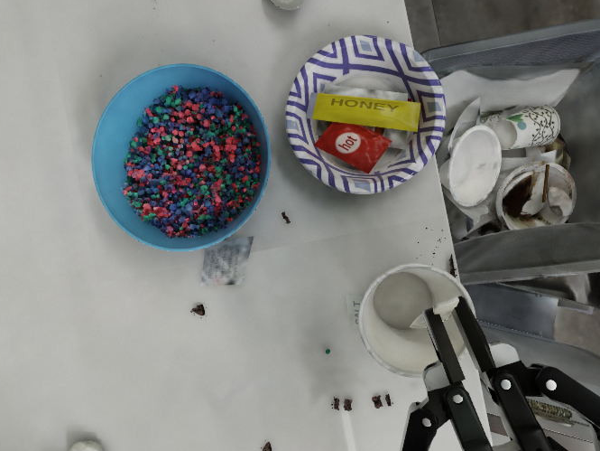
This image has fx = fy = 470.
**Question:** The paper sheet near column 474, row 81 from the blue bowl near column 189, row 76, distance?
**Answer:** about 23.3 in

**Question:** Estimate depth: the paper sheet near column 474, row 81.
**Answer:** about 33.6 in

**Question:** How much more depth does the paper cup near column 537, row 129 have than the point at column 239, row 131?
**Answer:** about 18.5 in

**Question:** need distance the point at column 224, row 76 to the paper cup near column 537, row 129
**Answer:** about 28.5 in

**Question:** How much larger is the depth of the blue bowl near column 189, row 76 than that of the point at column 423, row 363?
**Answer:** about 2.9 in

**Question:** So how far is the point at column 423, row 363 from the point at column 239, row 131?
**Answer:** about 10.5 in

